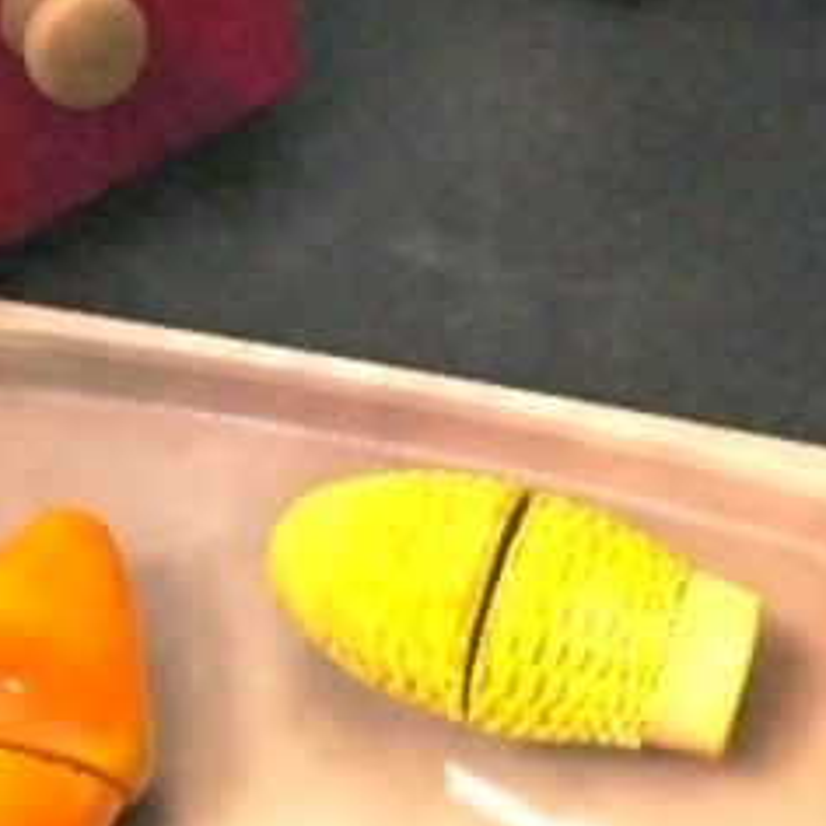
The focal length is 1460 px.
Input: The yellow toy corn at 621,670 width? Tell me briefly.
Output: It measures about 38 mm.
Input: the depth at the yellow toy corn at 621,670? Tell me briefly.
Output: Roughly 209 mm.
